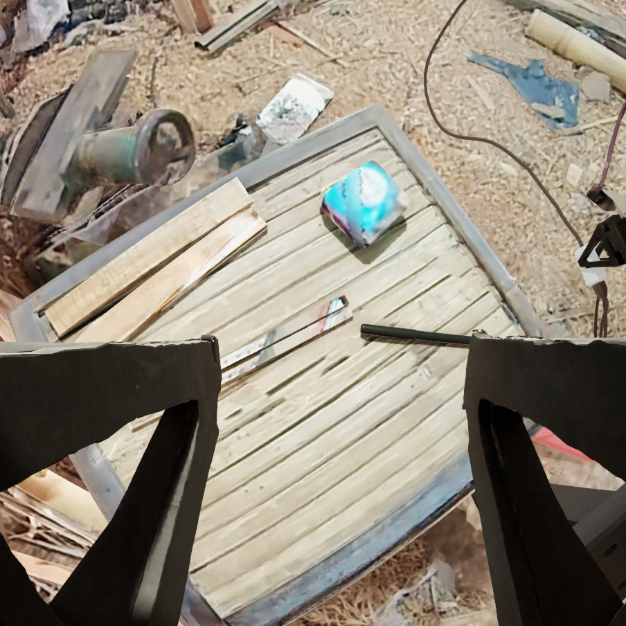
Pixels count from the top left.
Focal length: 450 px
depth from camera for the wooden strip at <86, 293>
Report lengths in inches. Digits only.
13.4
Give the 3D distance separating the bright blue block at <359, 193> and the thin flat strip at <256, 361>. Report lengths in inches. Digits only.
6.3
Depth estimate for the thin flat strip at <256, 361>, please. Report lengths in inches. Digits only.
13.8
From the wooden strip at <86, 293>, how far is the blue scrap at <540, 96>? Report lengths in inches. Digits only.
39.2
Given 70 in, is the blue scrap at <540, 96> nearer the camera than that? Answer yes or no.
Yes
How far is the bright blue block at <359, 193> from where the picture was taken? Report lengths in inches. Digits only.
14.3
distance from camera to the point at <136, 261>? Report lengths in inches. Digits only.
13.8
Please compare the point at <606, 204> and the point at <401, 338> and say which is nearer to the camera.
point at <401, 338>
